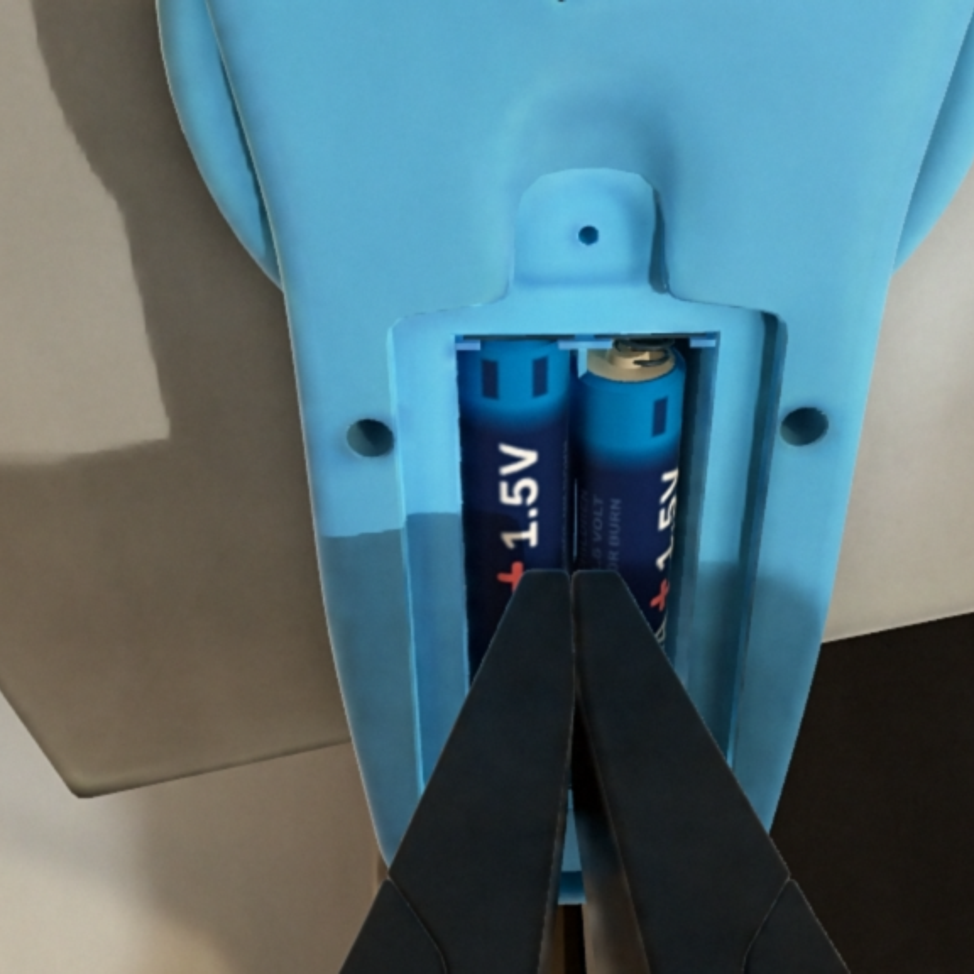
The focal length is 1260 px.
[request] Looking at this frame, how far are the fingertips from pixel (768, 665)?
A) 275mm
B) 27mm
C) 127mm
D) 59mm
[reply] B) 27mm
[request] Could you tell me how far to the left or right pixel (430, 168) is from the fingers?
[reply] 11mm to the left
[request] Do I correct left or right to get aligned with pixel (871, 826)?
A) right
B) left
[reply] A) right
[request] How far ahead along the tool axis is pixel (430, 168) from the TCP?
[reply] 15mm
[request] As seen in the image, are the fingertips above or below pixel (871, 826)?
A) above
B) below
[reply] A) above
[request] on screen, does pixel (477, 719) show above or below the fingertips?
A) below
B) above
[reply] A) below
